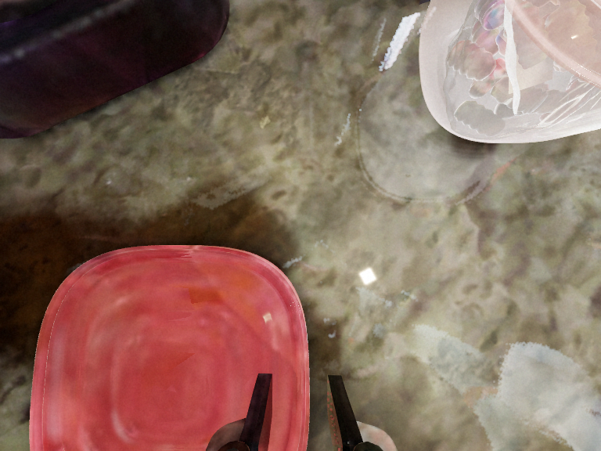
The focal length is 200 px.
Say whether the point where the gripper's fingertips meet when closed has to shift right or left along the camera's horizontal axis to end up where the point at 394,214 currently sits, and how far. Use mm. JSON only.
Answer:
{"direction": "right", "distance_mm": 64}

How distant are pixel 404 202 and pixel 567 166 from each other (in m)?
0.118

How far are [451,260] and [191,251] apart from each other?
168 mm

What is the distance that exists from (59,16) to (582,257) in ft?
1.101

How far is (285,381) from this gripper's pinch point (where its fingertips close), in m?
0.018

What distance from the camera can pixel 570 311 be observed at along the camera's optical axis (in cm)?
13.1

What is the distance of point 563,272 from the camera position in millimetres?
133

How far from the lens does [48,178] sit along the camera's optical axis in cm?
13.6

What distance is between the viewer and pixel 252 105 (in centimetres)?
14.2

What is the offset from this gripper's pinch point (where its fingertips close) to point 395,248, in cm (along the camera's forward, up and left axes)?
(2.9, 7.3, -6.4)

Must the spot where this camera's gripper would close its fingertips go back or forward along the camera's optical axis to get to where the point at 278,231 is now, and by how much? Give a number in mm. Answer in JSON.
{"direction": "forward", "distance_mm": 30}

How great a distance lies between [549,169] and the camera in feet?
0.458

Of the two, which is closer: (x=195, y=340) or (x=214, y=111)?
(x=195, y=340)

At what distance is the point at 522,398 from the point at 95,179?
1.030 feet

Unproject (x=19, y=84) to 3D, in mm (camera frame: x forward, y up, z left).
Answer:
(111, 78, 155)

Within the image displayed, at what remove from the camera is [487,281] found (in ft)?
0.435

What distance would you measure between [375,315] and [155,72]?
0.220 metres

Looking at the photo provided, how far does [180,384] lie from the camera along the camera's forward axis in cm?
11.5

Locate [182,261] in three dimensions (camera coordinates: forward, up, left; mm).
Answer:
(124, -22, 73)

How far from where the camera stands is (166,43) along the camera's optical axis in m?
0.125

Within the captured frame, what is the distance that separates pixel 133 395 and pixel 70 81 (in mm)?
188

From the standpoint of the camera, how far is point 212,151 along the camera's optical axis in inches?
5.47

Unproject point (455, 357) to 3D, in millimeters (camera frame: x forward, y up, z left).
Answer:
(128, -85, -99)

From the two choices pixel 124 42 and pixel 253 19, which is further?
pixel 253 19
